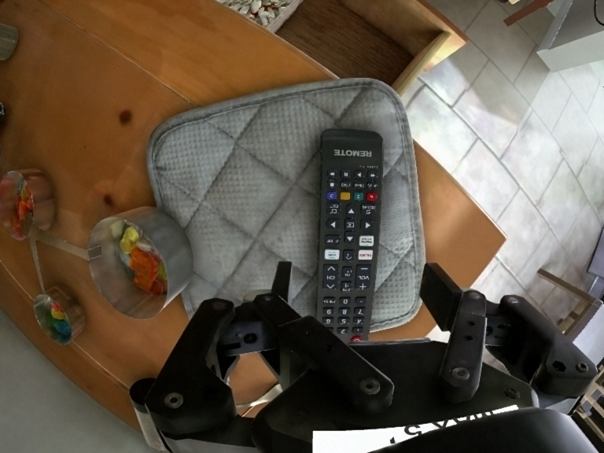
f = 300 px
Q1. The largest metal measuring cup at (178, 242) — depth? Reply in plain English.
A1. The largest metal measuring cup at (178, 242) has a depth from the camera of 21.3 centimeters.

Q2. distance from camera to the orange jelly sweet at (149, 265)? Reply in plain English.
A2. By my estimate, the orange jelly sweet at (149, 265) is 23.4 centimeters from the camera.

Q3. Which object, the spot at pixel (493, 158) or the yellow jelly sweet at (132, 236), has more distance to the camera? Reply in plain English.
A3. Comparing the spot at pixel (493, 158) with the yellow jelly sweet at (132, 236), the object at greater depth is the spot at pixel (493, 158).

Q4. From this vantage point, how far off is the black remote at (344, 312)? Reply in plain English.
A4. The distance between the lens and the black remote at (344, 312) is 21.9 centimeters.

